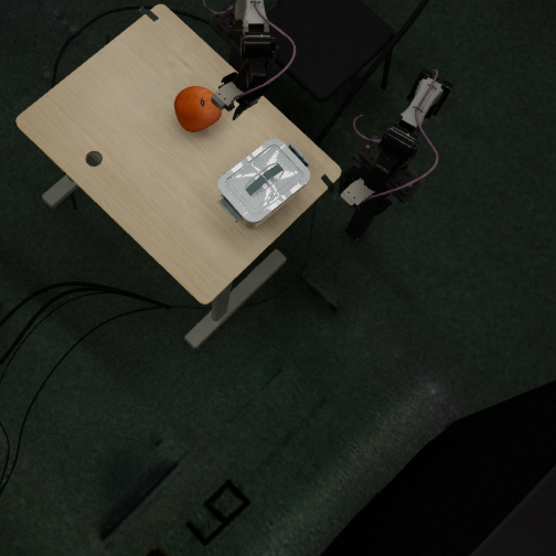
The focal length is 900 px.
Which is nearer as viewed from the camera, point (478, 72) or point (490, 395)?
point (490, 395)

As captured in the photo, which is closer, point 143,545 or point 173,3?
point 143,545

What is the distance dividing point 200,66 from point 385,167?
882mm

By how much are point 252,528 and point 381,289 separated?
952mm

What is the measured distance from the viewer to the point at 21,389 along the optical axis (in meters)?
3.04

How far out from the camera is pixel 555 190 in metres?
3.43

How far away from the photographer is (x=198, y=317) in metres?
3.16

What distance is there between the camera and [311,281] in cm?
323.9

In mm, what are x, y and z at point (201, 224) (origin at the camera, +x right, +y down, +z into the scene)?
(-224, -157, 2639)

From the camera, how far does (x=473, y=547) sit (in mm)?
1520

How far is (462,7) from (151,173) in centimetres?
166.0

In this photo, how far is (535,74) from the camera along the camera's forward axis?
356.7cm

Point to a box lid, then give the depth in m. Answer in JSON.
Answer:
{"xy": [260, 195], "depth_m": 2.540}

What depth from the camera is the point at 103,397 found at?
3.05 meters

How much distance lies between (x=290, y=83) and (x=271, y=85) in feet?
0.24

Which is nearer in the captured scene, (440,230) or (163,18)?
(163,18)

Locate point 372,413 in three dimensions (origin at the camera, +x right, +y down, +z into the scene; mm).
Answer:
(327, 469, 3128)

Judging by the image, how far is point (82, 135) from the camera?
268.0 cm
